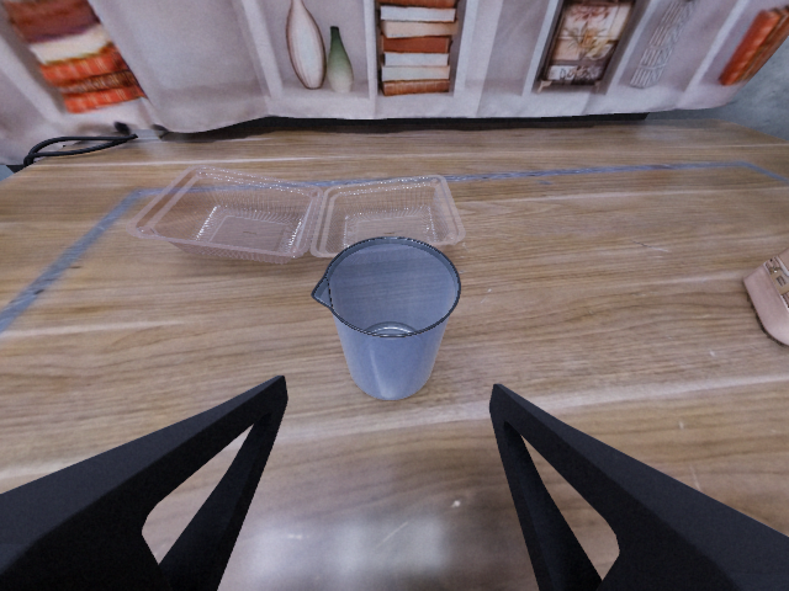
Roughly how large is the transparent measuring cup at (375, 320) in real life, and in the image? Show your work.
Actual span ≈ 10.2 cm
Edge pixels: (353, 380), (407, 237)
Span in pixels = √((407 - 353)² + (380 - 237)²) = 153 px
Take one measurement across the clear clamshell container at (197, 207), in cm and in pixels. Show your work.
Actual span ≈ 30.5 cm
Edge pixels: (139, 212), (462, 224)
Span in pixels = √((462 - 139)² + (224 - 212)²) = 323 px
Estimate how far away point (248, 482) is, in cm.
8.6
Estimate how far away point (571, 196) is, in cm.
38.9
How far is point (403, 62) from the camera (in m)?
0.465
